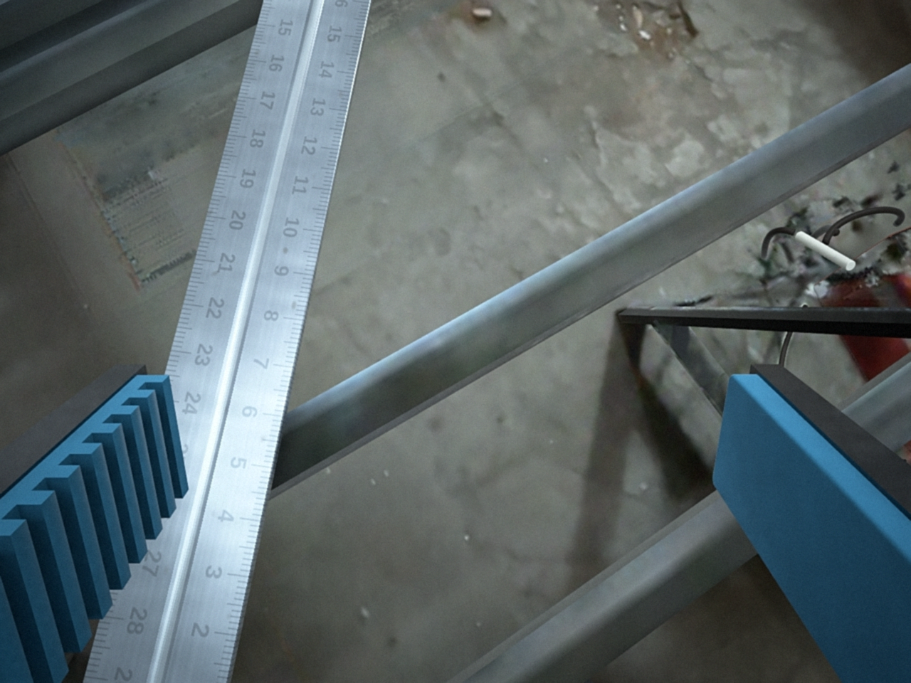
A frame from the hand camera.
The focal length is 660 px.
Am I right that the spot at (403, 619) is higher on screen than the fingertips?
no
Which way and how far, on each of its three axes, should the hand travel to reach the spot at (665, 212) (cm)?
right: 4.9 centimetres, up: 1.3 centimetres, forward: 7.9 centimetres
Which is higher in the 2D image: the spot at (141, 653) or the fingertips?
the fingertips
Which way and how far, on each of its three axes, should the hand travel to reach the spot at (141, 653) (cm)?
left: 5.5 centimetres, down: 5.4 centimetres, forward: 1.6 centimetres
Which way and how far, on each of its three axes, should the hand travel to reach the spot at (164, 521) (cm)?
left: 5.4 centimetres, down: 3.6 centimetres, forward: 3.0 centimetres
